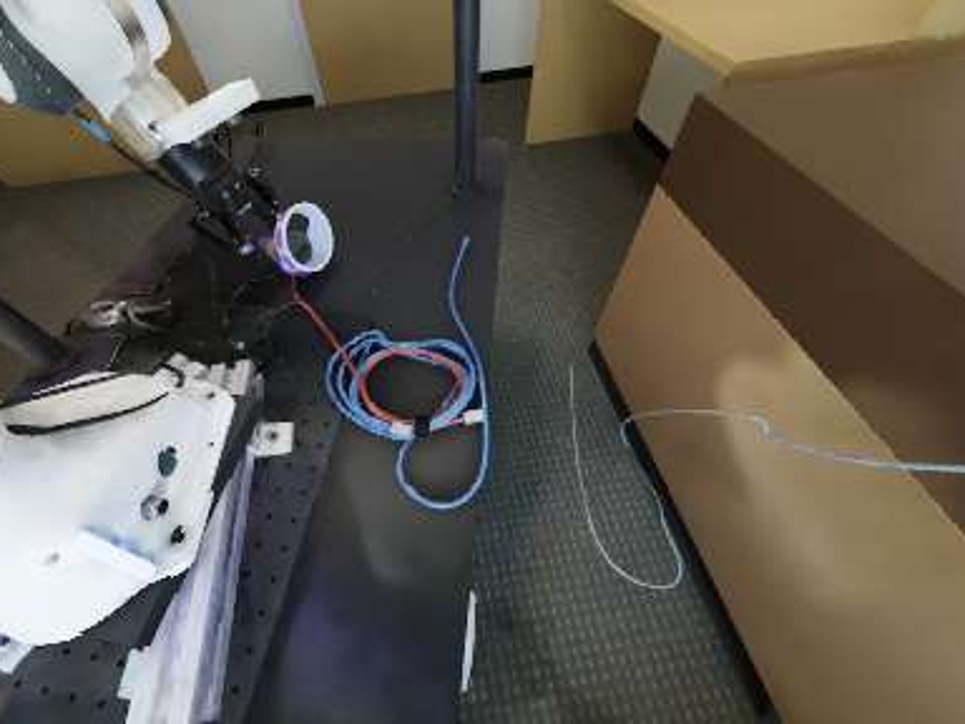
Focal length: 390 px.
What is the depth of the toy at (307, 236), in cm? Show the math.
Physical size ~ 9.7 cm
Opposite edges: (279, 265), (326, 217)
Size in the image = sqrt((326 - 279)**2 + (265 - 217)**2) = 67 px
Distance from the camera = focal length * physical size / size in the image = 390 * 9.7 / 67 = 56.5 cm
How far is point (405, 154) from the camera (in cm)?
79.6
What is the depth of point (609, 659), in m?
0.84
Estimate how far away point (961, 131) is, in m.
0.56
